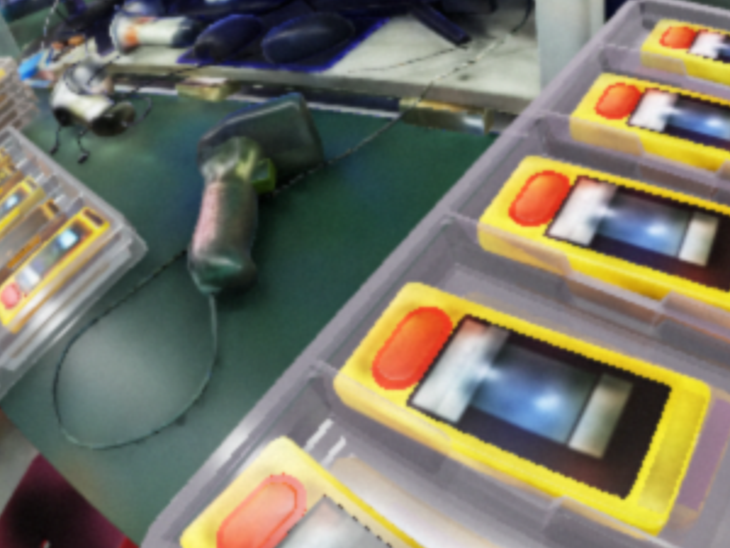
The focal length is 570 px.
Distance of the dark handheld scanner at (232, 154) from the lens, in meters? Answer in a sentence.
Seen from the camera, the dark handheld scanner at (232, 154) lies at a depth of 0.441 m.
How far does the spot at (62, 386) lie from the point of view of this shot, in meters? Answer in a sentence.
The image puts the spot at (62, 386) at a depth of 0.396 m.
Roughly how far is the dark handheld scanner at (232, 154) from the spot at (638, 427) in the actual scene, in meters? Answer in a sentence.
As the crow flies, the dark handheld scanner at (232, 154) to the spot at (638, 427) is 0.367 m.
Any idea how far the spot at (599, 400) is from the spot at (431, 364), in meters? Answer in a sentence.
The segment joining the spot at (599, 400) and the spot at (431, 364) has a length of 0.062 m.
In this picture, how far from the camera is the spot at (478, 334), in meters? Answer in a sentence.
Looking through the camera, the spot at (478, 334) is about 0.210 m away.
